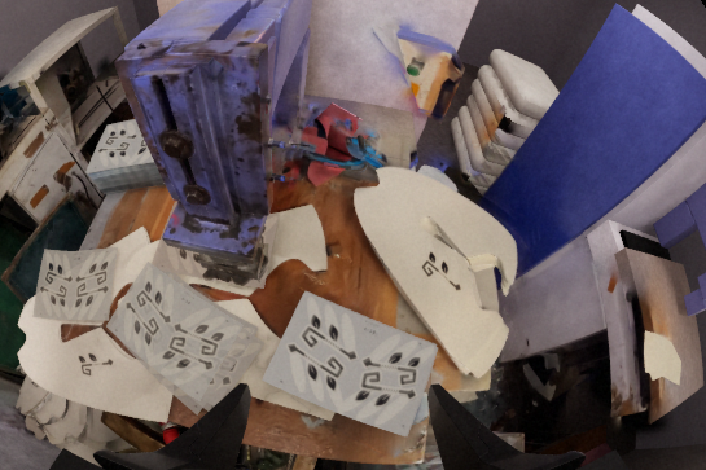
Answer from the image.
Report the horizontal and vertical correction that brings the gripper in line with the purple-blue press machine seen at [226, 58]. I need it in centimetres.

Move 7.9 centimeters to the left and 17.6 centimeters up.

Give the horizontal offset in the image from the fingertips to the point at [154, 34]. I need it in centimetres.

Just about 15.7 centimeters to the left.

Say whether the point at [463, 266] is left of the gripper. True or false?

False.

How far in front of the end effector tip, along its axis, is the purple-blue press machine seen at [226, 58] in centimetres?

10.2 centimeters from the fingertips.

Would a move to the left bring the gripper in line with the point at [441, 266]? True or false?

False.

How big a vertical shift, in the tool frame, aims the gripper at the point at [154, 34] in centimetres?

About 22.1 centimeters up.

Forward distance along the approach axis, fingertips to the point at [154, 34] in centimetres?

12.4 centimeters in the pointing direction.

